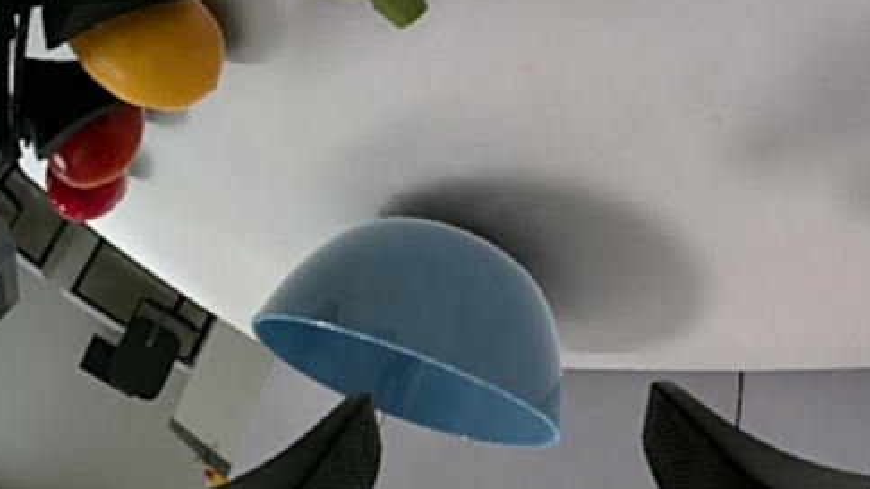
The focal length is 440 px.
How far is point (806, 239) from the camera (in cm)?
18.2
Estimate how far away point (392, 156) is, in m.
0.225
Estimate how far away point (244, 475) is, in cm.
7.2
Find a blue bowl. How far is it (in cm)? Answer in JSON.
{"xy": [460, 312], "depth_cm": 19.1}
